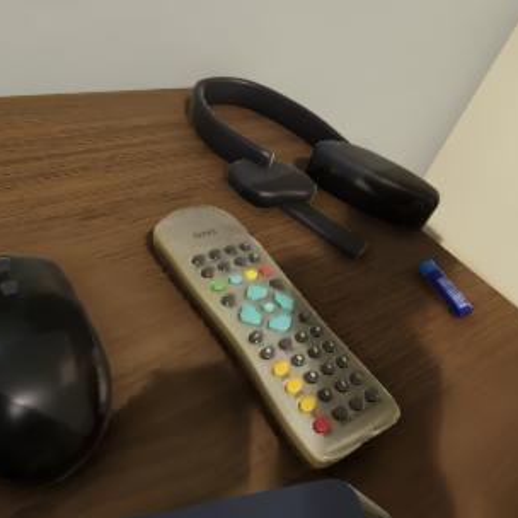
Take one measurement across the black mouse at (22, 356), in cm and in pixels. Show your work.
Real span ≈ 9.9 cm
Endpoints: (14, 255), (34, 488)
Apparent span = √((34 − 14)² + (488 − 255)²) = 234 px
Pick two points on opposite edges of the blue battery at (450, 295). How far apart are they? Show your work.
Real span ≈ 4.4 cm
Endpoints: (424, 262), (466, 315)
Apparent span = √((466 − 424)² + (315 − 262)²) = 68 px
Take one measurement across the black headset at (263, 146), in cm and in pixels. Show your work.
Real span ≈ 18.9 cm
Endpoints: (190, 102), (392, 224)
Apparent span = √((392 − 190)² + (224 − 102)²) = 236 px
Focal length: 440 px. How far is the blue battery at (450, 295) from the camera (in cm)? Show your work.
Depth = focal length × real span ÷ apparent span = 440 × 4.4 ÷ 68 = 28.5 cm
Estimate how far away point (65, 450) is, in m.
0.160
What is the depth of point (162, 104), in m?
0.401
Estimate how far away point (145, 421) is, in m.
0.188
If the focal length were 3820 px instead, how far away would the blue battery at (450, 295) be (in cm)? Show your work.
Depth = focal length × real span ÷ apparent span = 3820 × 4.4 ÷ 68 = 247.2 cm
